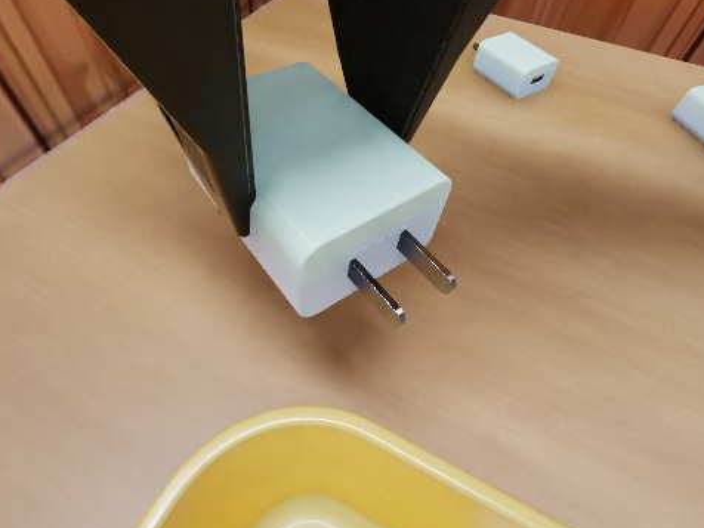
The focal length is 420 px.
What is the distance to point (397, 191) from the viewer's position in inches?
2.92

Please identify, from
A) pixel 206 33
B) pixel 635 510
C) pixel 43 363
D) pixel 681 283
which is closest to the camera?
pixel 206 33

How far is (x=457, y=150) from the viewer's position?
0.276 m

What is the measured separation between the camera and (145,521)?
0.304 feet

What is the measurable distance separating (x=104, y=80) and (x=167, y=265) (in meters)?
0.202

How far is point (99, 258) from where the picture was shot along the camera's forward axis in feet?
0.695

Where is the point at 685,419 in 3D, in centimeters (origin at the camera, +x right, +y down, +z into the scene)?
(14.1, 6.6, 17.9)

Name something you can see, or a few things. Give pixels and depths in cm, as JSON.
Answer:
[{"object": "white plug", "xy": [370, 212], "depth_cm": 7.0}]

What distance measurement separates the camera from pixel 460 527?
4.47 inches

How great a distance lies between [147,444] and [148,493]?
0.018 m

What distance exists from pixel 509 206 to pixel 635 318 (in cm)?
8.6

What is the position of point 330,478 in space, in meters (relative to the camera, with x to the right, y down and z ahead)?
(-0.007, 0.069, 0.134)

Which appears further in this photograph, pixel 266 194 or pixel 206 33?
pixel 266 194

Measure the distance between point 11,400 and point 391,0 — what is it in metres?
0.203

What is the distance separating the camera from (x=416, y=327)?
7.79 inches

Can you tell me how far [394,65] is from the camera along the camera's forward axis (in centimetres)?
7.9

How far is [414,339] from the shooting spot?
194 mm

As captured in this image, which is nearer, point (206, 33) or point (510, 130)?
point (206, 33)
